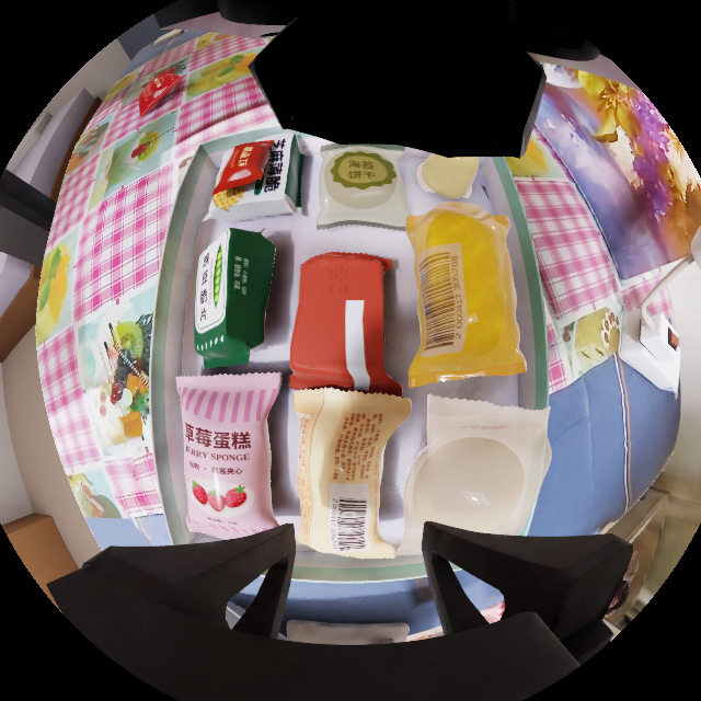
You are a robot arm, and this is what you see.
- the translucent snack packet near [496, 451] distance from lens: 3.7 inches
- camera range to the red snack pack near [321, 353]: 5.0 inches
- measured depth of the yellow snack pack near [449, 243]: 4.5 inches
- which farther the pale green cookie pack near [374, 180] or the green snack pack near [238, 291]: the pale green cookie pack
- the point at [66, 428] z-depth: 5.7 inches
- relative depth the point at [540, 294] wrt the cream snack cake pack near [343, 521]: 1.0 inches
- the point at [272, 413]/the pink cake pack near [214, 448] farther from lens: the point at [272, 413]
